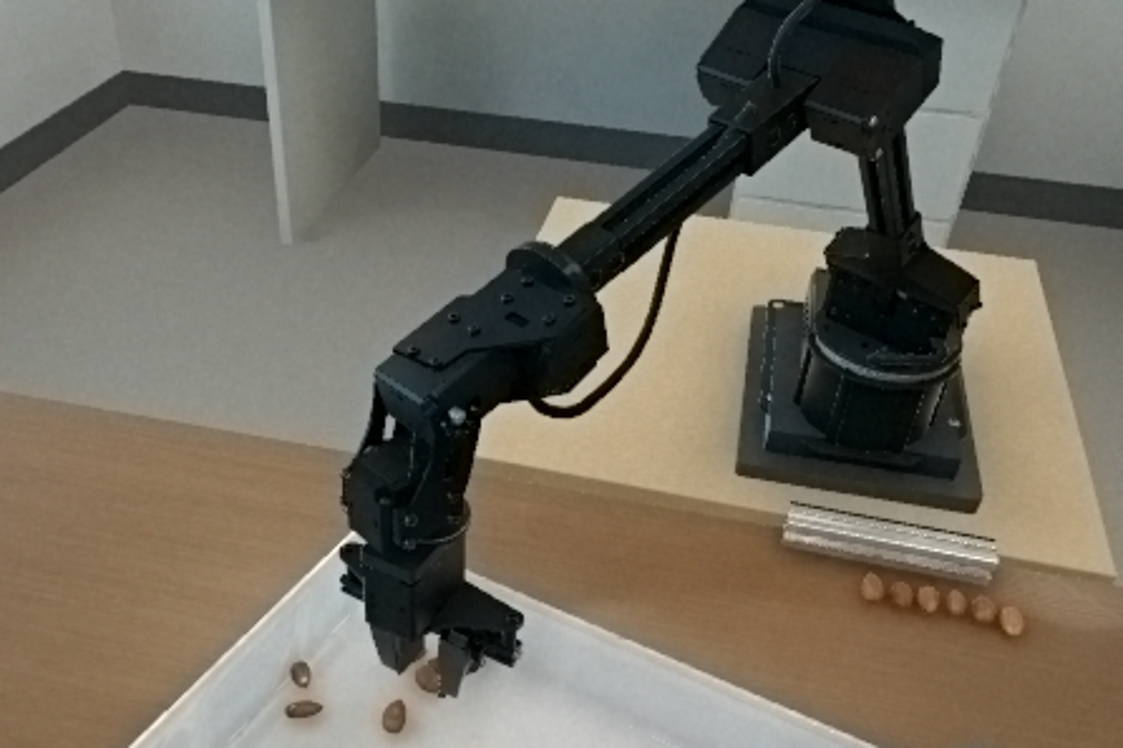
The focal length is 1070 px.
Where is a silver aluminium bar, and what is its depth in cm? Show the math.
Pixel: (819, 532)
Opposite edges: (786, 522), (998, 564)
Apparent size = √((998 − 786)² + (564 − 522)²) = 216 px
True size ≈ 12.4 cm
Distance = focal length × true size ÷ apparent size = 1070 × 12.4 ÷ 216 = 61.4 cm
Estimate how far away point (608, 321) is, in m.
0.96
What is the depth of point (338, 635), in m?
0.61
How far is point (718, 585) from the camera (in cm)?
65.2
